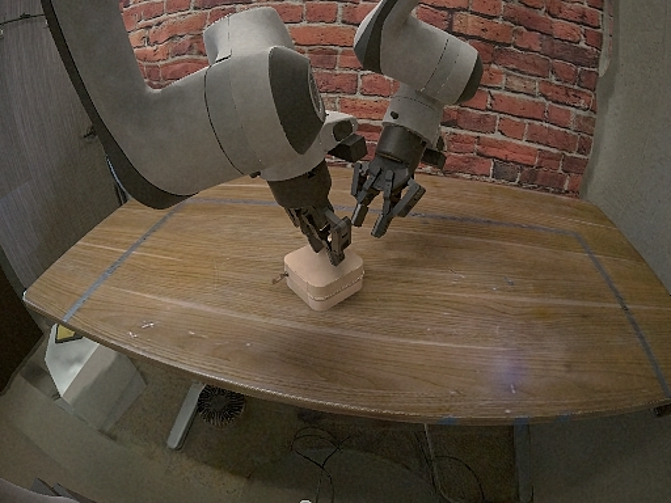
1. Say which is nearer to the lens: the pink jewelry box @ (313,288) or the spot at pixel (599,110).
the pink jewelry box @ (313,288)
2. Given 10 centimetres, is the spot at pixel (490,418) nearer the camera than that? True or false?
false
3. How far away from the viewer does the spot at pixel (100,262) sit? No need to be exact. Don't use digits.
fifty-five centimetres
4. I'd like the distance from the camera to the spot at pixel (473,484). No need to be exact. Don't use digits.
eighty-seven centimetres
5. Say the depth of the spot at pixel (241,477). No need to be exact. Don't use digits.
ninety-one centimetres
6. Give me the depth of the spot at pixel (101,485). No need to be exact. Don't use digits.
seventy-six centimetres
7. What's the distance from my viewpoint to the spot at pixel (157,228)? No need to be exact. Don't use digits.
sixty-six centimetres
